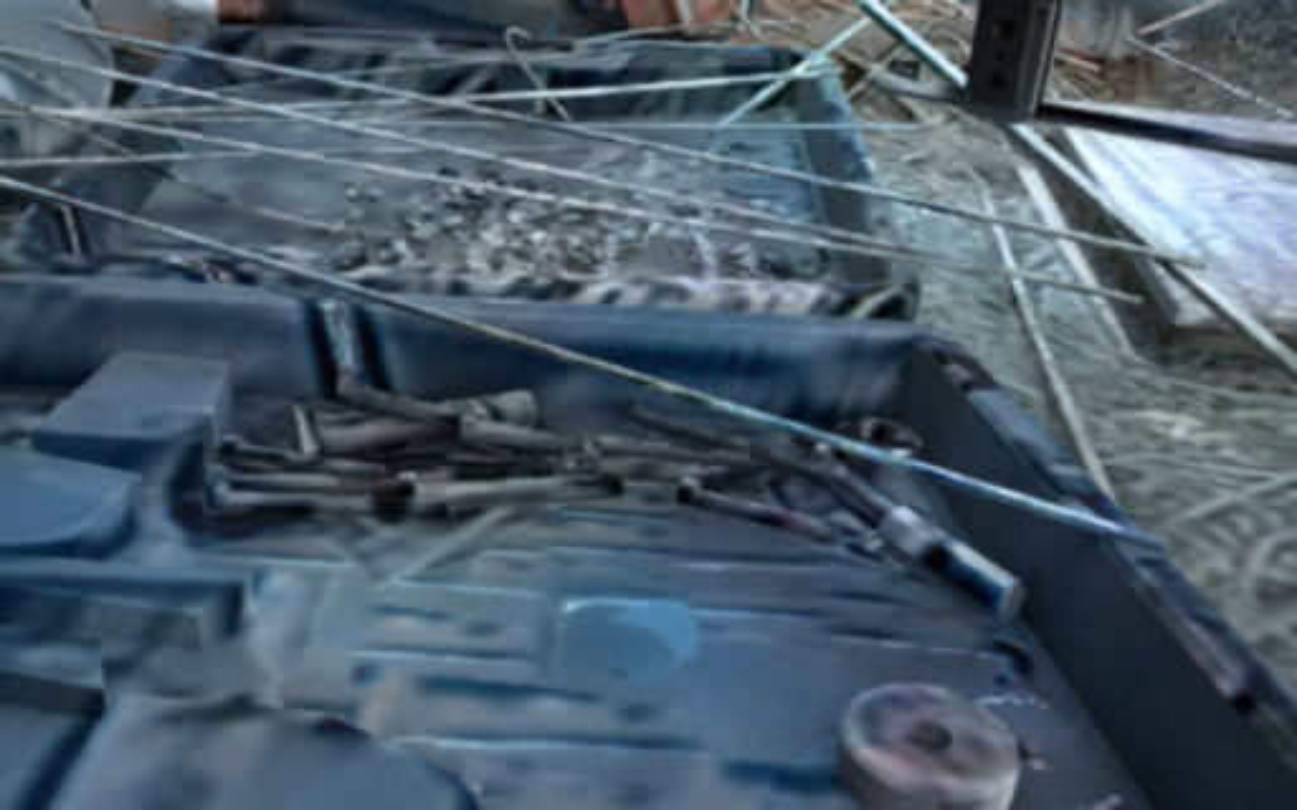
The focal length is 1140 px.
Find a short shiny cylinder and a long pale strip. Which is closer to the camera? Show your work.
Short shiny cylinder: at (895, 532), depth: about 27.9 cm
Long pale strip: at (1019, 132), depth: about 47.1 cm
Comparison: 27.9 < 47.1
Answer: short shiny cylinder
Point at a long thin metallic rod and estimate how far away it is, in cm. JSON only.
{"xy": [1224, 140], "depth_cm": 34.0}
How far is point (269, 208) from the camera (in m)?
0.46
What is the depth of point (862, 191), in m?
0.44
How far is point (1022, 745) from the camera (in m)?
0.22
